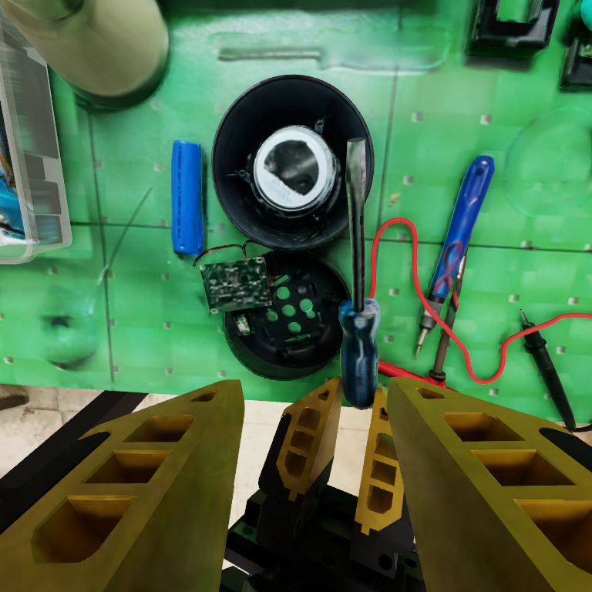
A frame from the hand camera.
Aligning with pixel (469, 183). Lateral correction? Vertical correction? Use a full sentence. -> The horizontal and vertical correction to target pixel (469, 183) is 10.9 centimeters right and 3.1 centimeters up.
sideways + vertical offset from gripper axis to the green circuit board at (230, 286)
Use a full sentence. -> To line the gripper up with the green circuit board at (230, 286) in its own frame, it should move 5.5 centimeters left and 3.5 centimeters down.
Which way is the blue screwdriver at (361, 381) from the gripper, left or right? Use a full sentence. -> Horizontally, the blue screwdriver at (361, 381) is offset from the gripper to the right.
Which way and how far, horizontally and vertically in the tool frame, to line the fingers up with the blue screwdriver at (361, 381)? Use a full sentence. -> Aligning the claw with the blue screwdriver at (361, 381) in the gripper's own frame takes 2.8 centimeters right and 4.8 centimeters down.
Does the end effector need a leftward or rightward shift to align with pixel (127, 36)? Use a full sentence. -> In this image, pixel (127, 36) sits on the gripper's left.
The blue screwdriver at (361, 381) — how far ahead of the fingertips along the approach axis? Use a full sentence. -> The blue screwdriver at (361, 381) lies ahead of the gripper tips, along the gripper axis, by 5.1 centimeters.
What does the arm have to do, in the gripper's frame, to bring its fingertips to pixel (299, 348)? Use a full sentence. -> The TCP reaches pixel (299, 348) after a tool-frame translation of 0.5 centimeters left, 9.3 centimeters down and 13.0 centimeters forward.
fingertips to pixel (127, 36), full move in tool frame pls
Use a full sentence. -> Using the gripper's own axes, the move from the fingertips to pixel (127, 36) is 10.4 centimeters left, 11.0 centimeters up and 15.8 centimeters forward.
